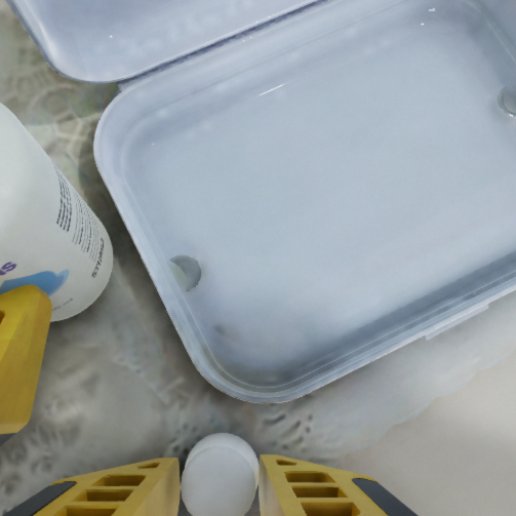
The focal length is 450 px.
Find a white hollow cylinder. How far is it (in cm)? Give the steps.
Position in the image: (204, 493)
Edges: (184, 469), (255, 490)
Size in pixels = sqrt((255 - 184)^2 + (490 - 469)^2) = 74 px
True size ≈ 2.0 cm
Depth = focal length * true size / size in pixels = 450 * 2.0 / 74 = 12.2 cm
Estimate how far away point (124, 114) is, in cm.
15.6
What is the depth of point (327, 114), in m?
0.175
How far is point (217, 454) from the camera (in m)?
0.121
